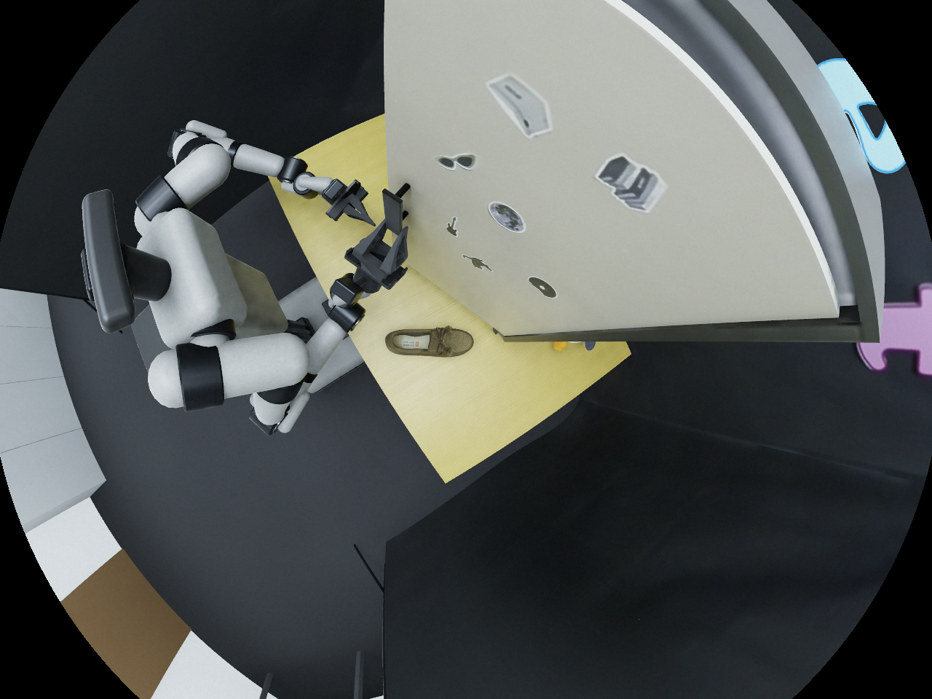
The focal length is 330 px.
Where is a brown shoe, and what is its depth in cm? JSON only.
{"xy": [445, 346], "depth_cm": 91.7}
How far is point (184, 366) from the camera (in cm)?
30.9
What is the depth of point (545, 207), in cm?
27.3
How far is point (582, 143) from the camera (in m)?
0.178
